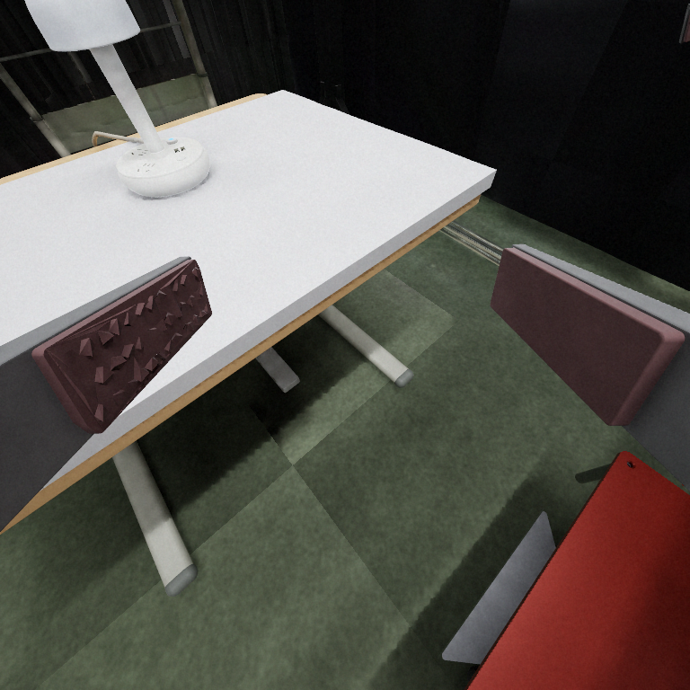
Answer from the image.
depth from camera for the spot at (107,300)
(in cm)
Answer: The range from the camera to the spot at (107,300) is 6.2 centimetres.
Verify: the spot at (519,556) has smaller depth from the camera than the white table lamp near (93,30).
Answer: No.
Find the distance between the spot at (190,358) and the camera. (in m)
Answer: Seen from the camera, the spot at (190,358) lies at a depth of 0.245 metres.
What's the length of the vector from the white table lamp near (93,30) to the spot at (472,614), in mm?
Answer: Between the white table lamp near (93,30) and the spot at (472,614), the distance is 900 millimetres.
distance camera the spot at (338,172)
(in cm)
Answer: Measured from the camera, the spot at (338,172) is 40.5 centimetres away.
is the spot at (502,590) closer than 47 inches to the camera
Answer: Yes.
